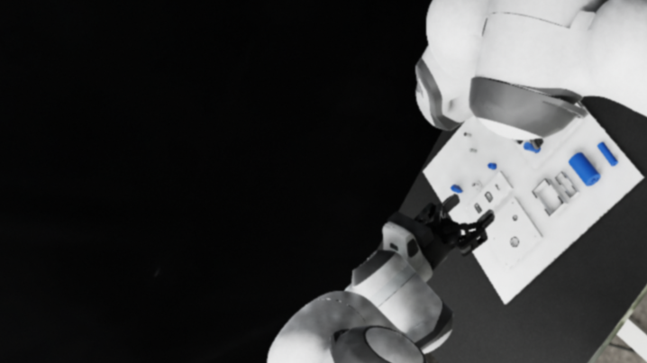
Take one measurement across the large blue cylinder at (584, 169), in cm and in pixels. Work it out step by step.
Real size ≈ 6.5 cm
Edge pixels: (573, 155), (595, 182)
Size in pixels = √((595 − 573)² + (182 − 155)²) = 35 px
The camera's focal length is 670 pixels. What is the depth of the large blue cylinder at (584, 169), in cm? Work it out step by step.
Depth = focal length × real size / size in pixels = 670 × 6.5 / 35 = 124.4 cm
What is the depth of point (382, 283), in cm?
105.3
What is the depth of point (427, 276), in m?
1.189
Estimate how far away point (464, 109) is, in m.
1.051
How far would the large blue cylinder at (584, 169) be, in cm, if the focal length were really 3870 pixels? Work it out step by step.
Depth = focal length × real size / size in pixels = 3870 × 6.5 / 35 = 718.7 cm
